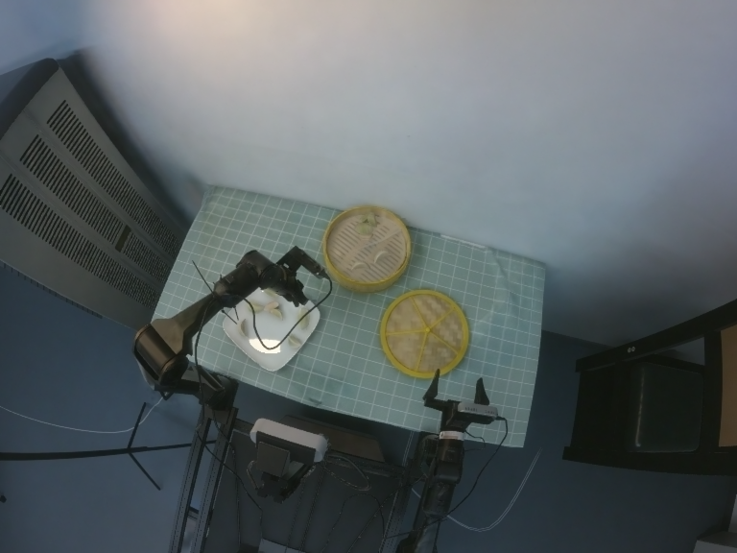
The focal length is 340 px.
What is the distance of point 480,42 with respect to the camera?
0.468 meters

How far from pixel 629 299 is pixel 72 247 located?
200.7cm

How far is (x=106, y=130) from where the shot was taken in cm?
91.5

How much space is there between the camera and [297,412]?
1.557m

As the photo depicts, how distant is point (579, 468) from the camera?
144.4 cm

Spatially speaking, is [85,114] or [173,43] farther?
[85,114]

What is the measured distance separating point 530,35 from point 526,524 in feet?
6.636

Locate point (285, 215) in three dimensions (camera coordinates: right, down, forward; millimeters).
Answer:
(-275, -202, 1096)

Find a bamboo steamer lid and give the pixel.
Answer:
[418,330]

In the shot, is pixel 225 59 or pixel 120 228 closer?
pixel 225 59

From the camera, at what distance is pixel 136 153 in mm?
1031

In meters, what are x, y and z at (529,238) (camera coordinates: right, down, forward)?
(0.492, -0.116, 0.962)

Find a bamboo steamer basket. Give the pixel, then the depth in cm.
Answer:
[369,285], 94.7 cm

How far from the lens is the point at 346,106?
69.0 centimetres

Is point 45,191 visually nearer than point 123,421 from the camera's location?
Yes

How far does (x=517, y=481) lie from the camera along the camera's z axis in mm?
1434

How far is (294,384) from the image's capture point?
0.898 meters

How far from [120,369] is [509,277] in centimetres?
204.1

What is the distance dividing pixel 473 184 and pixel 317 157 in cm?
42.2
